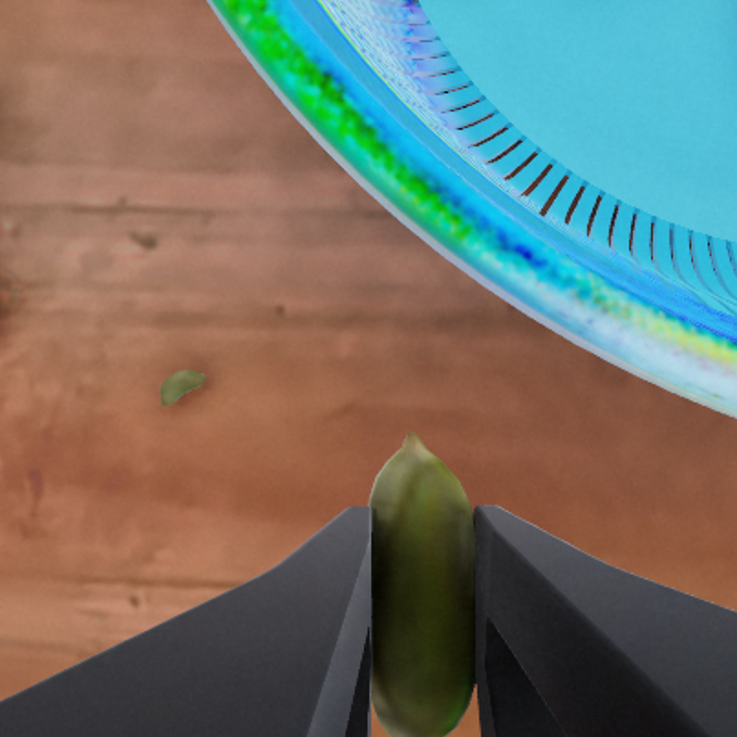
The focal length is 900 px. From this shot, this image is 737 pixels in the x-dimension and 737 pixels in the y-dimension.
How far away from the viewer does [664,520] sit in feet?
0.647

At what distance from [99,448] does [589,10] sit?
0.147 m

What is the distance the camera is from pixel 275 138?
20.4 cm

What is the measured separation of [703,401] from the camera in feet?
0.374

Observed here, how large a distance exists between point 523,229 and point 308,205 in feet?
0.333

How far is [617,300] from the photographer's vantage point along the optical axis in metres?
0.107

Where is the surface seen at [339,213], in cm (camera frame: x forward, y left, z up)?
(20.2, 0.7, 3.5)

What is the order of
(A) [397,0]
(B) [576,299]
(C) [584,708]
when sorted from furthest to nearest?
(A) [397,0]
(B) [576,299]
(C) [584,708]

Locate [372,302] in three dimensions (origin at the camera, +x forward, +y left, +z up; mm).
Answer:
(201, -1, 15)

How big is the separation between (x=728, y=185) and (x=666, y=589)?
0.514 ft

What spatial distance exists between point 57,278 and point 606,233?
119mm

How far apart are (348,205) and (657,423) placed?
0.084 meters

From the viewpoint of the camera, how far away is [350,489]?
0.199 metres

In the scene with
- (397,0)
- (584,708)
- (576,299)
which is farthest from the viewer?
(397,0)

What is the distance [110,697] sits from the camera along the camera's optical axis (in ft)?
0.147

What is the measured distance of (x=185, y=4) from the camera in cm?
20.6

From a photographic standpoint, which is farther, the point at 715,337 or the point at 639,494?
the point at 639,494

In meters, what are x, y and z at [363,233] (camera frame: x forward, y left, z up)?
(0.202, 0.001, 0.030)

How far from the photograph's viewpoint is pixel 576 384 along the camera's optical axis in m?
0.199

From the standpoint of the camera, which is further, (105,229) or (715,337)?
(105,229)

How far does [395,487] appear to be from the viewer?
0.340 ft

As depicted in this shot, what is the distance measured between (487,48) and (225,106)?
0.060m

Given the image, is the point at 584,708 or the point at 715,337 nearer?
the point at 584,708
